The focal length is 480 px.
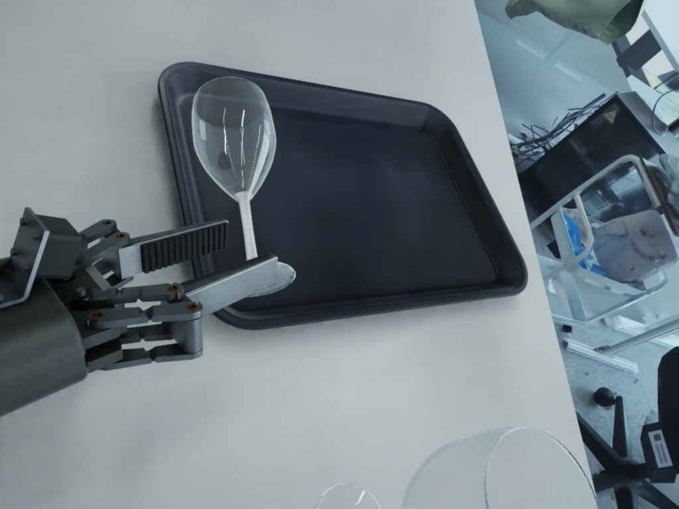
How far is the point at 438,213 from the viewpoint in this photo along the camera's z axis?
602 mm

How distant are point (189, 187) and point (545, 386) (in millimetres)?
438

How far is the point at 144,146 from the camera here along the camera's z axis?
45.1 centimetres

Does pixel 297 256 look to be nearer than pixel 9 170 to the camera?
No

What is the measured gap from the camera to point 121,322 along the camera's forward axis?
0.228 metres

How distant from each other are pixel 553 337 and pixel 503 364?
0.107 metres

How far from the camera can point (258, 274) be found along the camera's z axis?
0.974ft

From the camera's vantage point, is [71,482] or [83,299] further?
[71,482]

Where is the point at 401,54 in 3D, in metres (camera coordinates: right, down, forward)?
(0.100, -0.323, 0.770)

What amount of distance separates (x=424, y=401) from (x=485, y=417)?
7.5cm

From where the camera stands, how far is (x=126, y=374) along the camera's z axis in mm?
345

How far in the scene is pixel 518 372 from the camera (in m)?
0.531

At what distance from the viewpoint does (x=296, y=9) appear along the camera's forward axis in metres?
0.692

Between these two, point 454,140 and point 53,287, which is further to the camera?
point 454,140

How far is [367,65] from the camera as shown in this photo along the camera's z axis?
70.6 cm

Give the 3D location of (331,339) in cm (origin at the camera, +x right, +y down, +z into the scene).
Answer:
(-0.8, 7.9, 44.0)

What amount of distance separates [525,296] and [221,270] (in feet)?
1.464

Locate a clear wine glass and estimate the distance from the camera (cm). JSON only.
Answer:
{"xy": [231, 148], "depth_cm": 41.3}
